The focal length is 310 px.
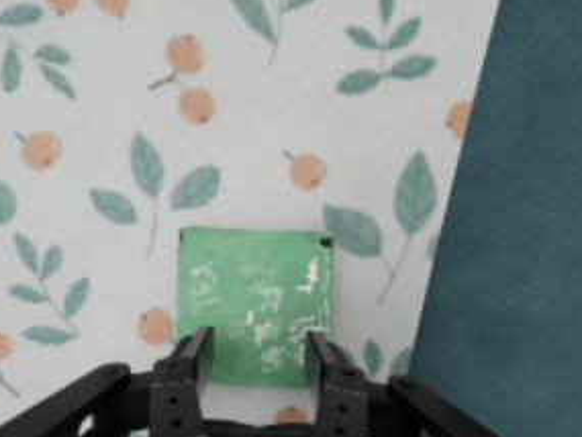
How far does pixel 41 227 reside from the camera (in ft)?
0.553

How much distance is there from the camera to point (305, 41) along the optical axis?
7.25 inches

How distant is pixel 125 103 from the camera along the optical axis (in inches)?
6.83

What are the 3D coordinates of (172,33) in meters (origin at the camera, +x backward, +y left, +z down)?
(-0.176, 0.069, -0.101)

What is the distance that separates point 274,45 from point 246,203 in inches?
3.50

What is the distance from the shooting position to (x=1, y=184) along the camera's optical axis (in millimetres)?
166

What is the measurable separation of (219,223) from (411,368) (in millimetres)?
149

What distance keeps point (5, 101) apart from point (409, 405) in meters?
0.246

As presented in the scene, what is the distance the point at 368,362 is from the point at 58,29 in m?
0.265

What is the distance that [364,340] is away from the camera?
0.621 ft

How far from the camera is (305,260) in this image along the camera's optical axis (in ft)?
0.591

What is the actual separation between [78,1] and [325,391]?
229 mm

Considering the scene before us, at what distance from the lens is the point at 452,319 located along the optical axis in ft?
0.642

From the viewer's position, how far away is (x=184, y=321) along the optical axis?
17.6 cm

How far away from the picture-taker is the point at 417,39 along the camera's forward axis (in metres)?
0.191

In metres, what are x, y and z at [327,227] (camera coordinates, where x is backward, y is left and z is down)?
(-0.186, -0.019, 0.007)

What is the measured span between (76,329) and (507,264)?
0.265 m

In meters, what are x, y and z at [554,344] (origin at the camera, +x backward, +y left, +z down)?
(-0.203, -0.159, 0.080)
